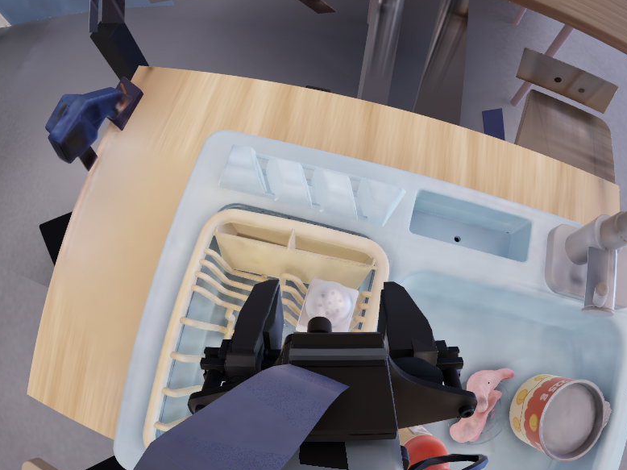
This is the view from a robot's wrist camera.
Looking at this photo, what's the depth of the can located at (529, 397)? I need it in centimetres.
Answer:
25.5 cm
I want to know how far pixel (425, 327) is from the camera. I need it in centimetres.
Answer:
14.0 cm
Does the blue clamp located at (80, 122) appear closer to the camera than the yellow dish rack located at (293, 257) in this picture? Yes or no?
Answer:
No
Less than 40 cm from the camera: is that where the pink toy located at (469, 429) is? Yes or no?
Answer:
Yes
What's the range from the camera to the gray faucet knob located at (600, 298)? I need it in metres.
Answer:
0.178 m
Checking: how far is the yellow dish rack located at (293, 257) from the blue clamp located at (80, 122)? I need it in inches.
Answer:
9.8 in
